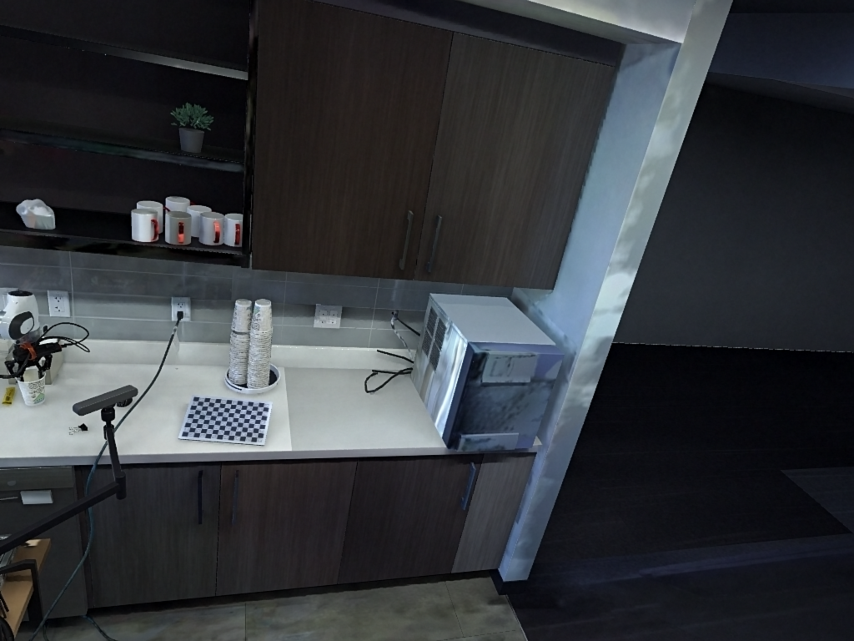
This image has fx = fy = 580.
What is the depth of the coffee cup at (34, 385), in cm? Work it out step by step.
True size ≈ 13.4 cm
Opposite edges: (27, 368), (41, 403)
Size in pixels = √((41 - 27)² + (403 - 368)²) = 38 px
Distance from the camera = focal length × true size / size in pixels = 580 × 13.4 / 38 = 204.5 cm
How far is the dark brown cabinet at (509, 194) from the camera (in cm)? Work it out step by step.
True size ≈ 86.5 cm
Opposite edges: (494, 286), (533, 49)
Size in pixels = √((533 - 494)² + (286 - 49)²) = 240 px
Distance from the camera = focal length × true size / size in pixels = 580 × 86.5 / 240 = 209.0 cm
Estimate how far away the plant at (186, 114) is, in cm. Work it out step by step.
True size ≈ 13.2 cm
Opposite edges: (171, 113), (213, 118)
Size in pixels = √((213 - 171)² + (118 - 113)²) = 42 px
Distance from the camera = focal length × true size / size in pixels = 580 × 13.2 / 42 = 182.3 cm
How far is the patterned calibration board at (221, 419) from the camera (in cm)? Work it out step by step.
True size ≈ 30.0 cm
Opposite edges: (185, 416), (268, 424)
Size in pixels = √((268 - 185)² + (424 - 416)²) = 83 px
Distance from the camera = focal length × true size / size in pixels = 580 × 30.0 / 83 = 209.6 cm
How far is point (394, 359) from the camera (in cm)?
275.5
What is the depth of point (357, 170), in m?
1.969
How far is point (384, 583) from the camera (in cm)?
269.7
